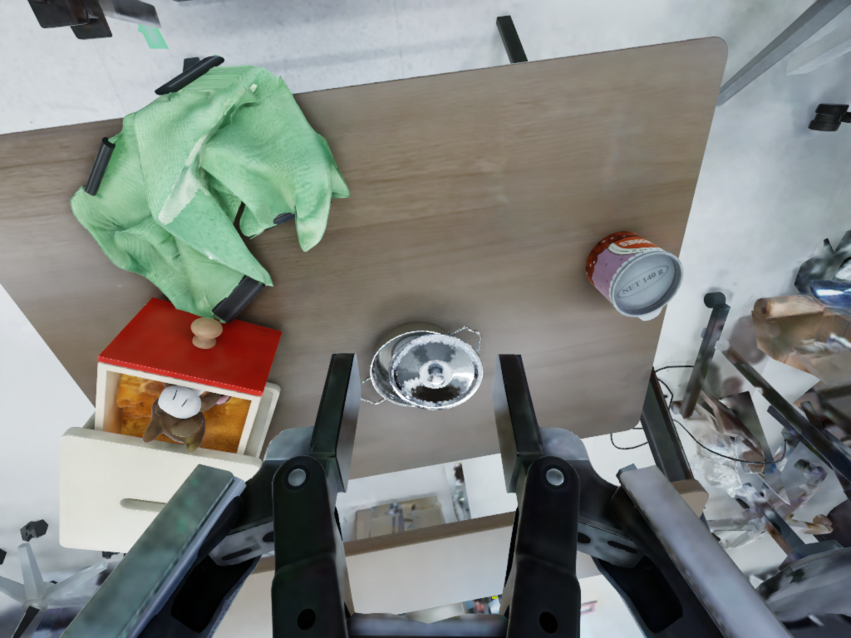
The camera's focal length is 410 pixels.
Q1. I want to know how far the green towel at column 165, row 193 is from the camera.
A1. About 27.7 cm

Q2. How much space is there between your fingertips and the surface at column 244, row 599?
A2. About 44.5 cm

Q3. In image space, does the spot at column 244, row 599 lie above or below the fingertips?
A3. Below

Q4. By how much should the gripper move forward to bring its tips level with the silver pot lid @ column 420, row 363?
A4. About 19.1 cm

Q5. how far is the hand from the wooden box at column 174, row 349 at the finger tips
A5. About 27.2 cm

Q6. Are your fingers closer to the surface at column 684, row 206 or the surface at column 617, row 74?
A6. The surface at column 617, row 74

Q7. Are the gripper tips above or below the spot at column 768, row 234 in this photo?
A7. Below

